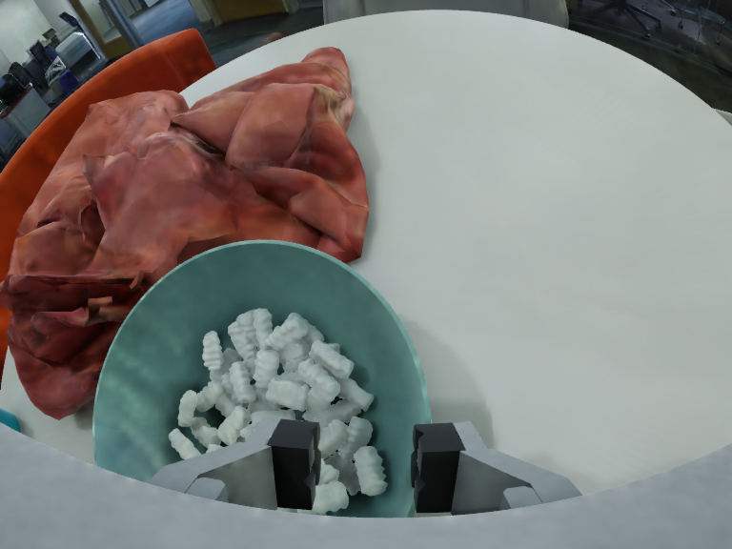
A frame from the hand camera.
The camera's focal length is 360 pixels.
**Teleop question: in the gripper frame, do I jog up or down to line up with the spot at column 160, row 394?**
down

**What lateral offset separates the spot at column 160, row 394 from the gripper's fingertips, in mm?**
left by 127 mm

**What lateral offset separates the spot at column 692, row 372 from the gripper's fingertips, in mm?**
right by 199 mm

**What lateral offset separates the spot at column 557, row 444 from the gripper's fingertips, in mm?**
right by 99 mm

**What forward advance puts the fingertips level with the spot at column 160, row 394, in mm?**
92 mm

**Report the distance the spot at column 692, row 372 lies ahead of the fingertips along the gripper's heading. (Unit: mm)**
64 mm

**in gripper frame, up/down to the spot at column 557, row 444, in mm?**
down by 47 mm

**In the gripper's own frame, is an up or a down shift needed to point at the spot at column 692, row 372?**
down

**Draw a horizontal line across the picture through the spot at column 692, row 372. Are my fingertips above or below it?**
below

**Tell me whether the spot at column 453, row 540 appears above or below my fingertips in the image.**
below

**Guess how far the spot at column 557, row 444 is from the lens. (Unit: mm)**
155 mm

